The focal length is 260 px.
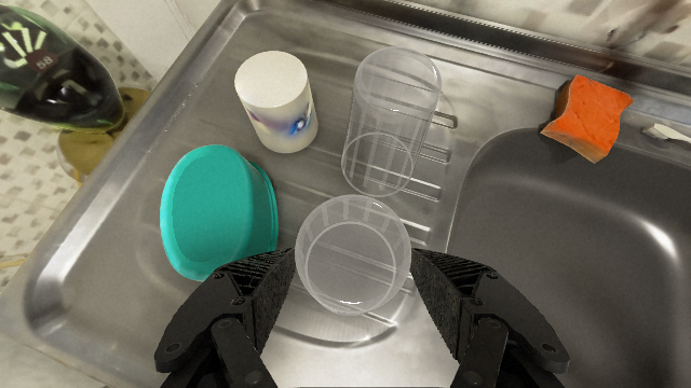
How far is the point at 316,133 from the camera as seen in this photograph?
13.39 inches

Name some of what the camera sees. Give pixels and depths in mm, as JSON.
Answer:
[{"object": "teal plastic tub", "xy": [220, 211], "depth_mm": 236}, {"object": "ribbed glass", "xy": [354, 255], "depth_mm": 139}, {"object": "painted cup", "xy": [257, 79], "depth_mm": 261}, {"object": "white toothbrush", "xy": [658, 132], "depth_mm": 327}, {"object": "orange sponge", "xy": [594, 107], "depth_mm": 324}]

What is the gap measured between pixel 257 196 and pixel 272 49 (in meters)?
0.26

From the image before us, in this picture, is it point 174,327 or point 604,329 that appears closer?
point 174,327

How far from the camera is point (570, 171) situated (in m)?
0.40

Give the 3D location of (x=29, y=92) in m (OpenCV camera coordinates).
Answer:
(-0.750, -0.242, 0.628)

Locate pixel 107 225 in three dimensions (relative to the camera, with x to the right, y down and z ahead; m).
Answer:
(-0.268, 0.036, 0.297)

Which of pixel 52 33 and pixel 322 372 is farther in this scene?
pixel 52 33

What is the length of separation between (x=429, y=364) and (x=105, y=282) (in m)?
0.34

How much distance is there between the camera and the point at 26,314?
0.841 feet

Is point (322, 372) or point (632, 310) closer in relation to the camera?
point (322, 372)

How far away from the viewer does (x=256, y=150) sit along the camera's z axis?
331 mm

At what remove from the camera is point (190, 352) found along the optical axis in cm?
7.5

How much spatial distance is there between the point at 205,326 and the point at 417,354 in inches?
9.23

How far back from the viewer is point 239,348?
0.07m

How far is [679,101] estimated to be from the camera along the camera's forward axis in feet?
1.12

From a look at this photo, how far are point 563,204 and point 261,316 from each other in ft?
1.61

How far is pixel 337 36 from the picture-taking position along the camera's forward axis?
0.40 meters
